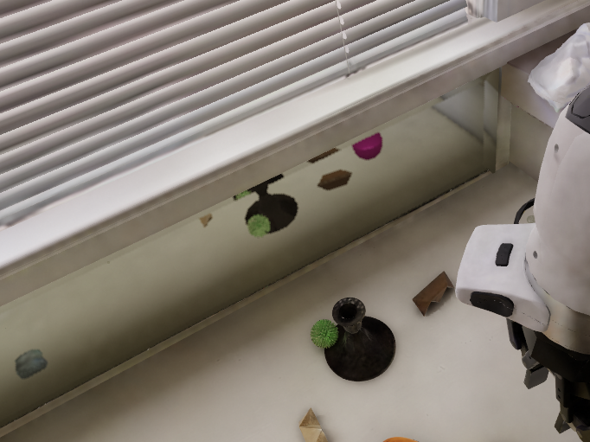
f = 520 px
Does the camera see point (506, 162) from a shorter distance than the brown angular block near (424, 301)?
Nope.
From this vantage point, how far off is point (576, 56)?
60.1 cm, roughly.
Is point (329, 107) farther from the camera than point (441, 285), or is it the other way around?
It's point (441, 285).
Depth to the dark candlestick holder near (361, 355), please.
Close to 67.2 cm.
